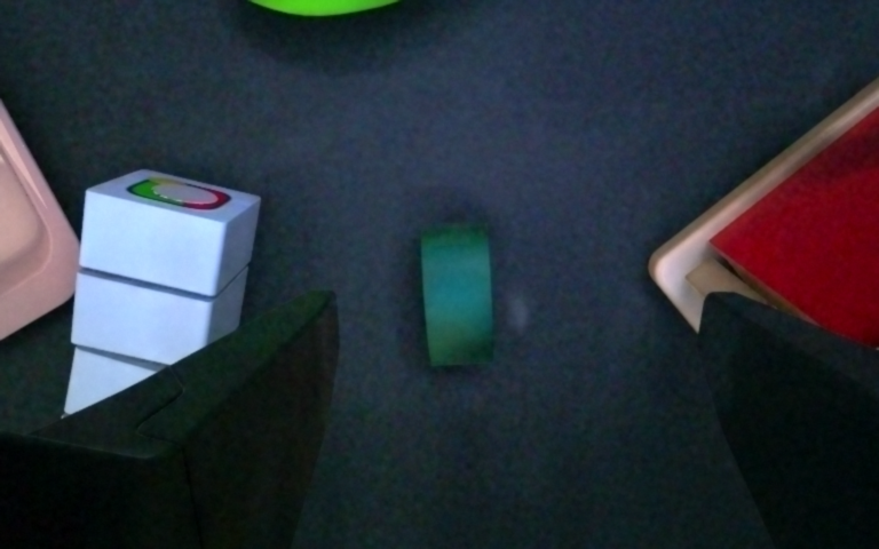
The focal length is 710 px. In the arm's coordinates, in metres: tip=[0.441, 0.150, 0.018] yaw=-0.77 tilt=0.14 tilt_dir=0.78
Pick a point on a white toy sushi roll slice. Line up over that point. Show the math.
White toy sushi roll slice: at (131, 238)
Spot straight below the gripper: (487, 194)
Gap right in the image: about -0.095 m
Gap up in the image: about -0.006 m
Image right, in the arm's axes = (cos(yaw), sin(yaw)) = (cos(-0.77), sin(-0.77)) = (0.718, -0.696)
Image up, in the arm's axes = (-sin(yaw), cos(yaw)) = (0.696, 0.718)
Move = gap right * image right + gap up * image up = -0.095 * (0.718, -0.696) + (-0.006) * (0.696, 0.718) = (-0.072, 0.062) m
Goal = tip + move = (0.441, 0.150) + (-0.072, 0.062) = (0.369, 0.212) m
Distance to move = sqrt((-0.072)^2 + 0.062^2) = 0.095 m
Lined up already (within 0.02 m)? 0.095 >= 0.02, so no
